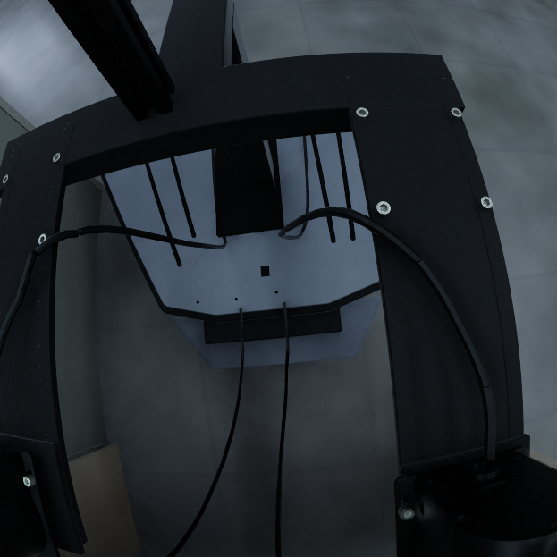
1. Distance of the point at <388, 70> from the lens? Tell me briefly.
Close to 21.0cm.
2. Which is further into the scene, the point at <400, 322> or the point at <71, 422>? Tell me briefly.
the point at <71, 422>
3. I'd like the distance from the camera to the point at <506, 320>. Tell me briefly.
It's roughly 16.6cm from the lens.
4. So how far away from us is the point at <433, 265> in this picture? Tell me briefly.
17.8cm or so.
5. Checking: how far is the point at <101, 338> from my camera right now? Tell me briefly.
Maybe 96.0cm.
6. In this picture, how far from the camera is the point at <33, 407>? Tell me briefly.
18.8cm, roughly.
